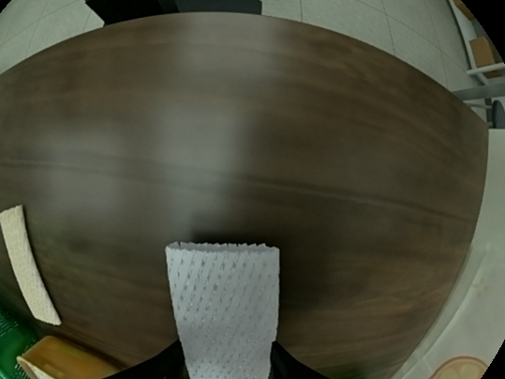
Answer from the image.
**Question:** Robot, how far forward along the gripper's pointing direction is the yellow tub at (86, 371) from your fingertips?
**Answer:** Approximately 7 mm.

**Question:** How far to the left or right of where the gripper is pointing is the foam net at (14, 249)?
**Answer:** Roughly 224 mm left for the foam net at (14, 249).

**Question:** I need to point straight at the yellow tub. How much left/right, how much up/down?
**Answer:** 157 mm left and 90 mm down, roughly.

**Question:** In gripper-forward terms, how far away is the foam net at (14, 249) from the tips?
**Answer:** 13 mm from the fingertips.

